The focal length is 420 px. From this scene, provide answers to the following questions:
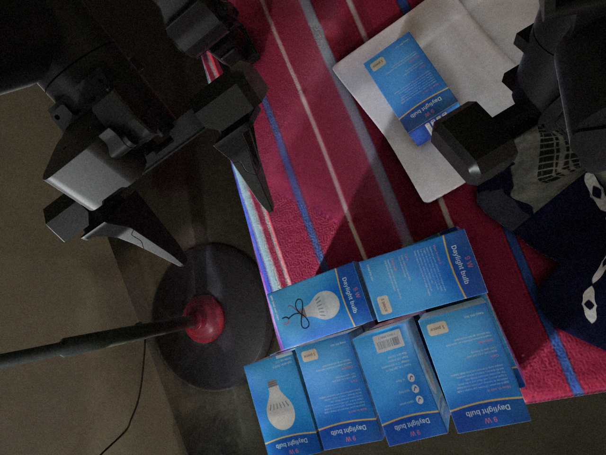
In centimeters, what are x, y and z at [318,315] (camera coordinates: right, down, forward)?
(1.8, 9.8, 46.8)

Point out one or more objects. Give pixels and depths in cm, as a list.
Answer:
- blue bulb box [396, 64]: 52.3 cm

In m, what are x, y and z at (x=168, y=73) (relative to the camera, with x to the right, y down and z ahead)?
(-0.566, -0.647, 1.764)

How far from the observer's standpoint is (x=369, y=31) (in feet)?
2.026

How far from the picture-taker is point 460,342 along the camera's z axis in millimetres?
411

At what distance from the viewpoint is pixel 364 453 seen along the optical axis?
4.372 feet

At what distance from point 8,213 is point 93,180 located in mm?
1533

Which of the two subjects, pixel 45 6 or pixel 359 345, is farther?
pixel 359 345

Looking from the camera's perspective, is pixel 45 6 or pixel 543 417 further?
pixel 543 417

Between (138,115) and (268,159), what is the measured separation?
440mm

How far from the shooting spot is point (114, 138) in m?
0.224

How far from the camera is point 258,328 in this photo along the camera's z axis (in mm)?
1477

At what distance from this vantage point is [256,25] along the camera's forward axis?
69.3 centimetres

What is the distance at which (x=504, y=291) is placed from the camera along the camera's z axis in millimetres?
522

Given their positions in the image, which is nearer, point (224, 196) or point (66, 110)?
point (66, 110)

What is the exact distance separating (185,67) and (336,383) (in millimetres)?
1608

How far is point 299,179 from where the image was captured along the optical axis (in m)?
0.641

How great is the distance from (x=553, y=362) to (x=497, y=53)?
0.389 metres
